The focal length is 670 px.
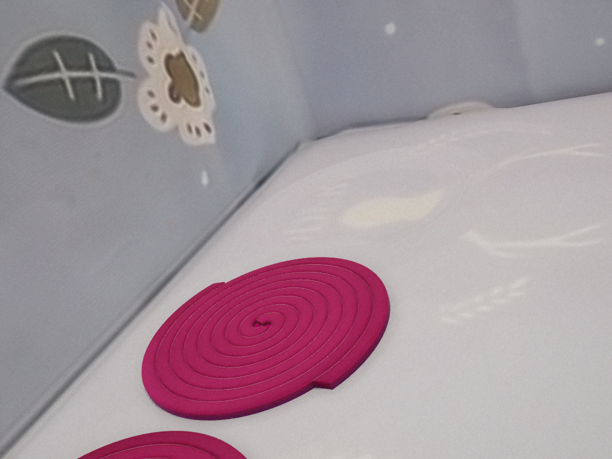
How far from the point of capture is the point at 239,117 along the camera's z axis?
49.2 cm

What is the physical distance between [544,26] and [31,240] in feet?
1.178

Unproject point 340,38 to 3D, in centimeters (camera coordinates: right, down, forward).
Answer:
(2.7, -14.7, 52.1)

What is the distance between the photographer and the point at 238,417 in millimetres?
281

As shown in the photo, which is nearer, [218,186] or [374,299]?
[374,299]

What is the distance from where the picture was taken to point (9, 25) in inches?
12.69

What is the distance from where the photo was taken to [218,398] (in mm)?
290

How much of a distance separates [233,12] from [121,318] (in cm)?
24.9

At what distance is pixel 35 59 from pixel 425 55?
0.288 m

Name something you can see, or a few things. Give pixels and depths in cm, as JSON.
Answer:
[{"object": "magenta spiral disc", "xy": [216, 362], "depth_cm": 31.4}]

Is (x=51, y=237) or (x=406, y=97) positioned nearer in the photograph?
(x=51, y=237)

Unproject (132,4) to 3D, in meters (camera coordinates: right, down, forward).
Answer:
(-0.103, -0.133, 0.398)

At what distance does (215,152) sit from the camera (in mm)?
461

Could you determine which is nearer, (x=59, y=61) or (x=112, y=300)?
(x=59, y=61)

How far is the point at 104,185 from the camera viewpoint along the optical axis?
36.9 centimetres

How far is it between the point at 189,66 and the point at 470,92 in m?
0.212

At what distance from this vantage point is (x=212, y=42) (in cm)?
47.2

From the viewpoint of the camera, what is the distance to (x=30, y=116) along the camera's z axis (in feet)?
1.083
